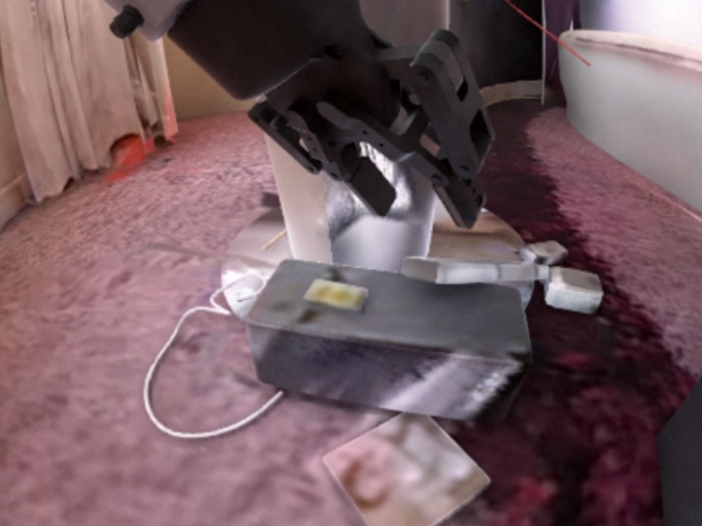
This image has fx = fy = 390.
### In this picture, how far from the camera is the grey case near column 336, row 350 in metres? Just the number.
0.249

### What distance separates the small square tile near column 431, row 473 from the camera in metres? Just the number.
0.229

### In this picture, how far from the camera is the white small plug adapter near column 580, row 297 in metres? Just the number.
0.356

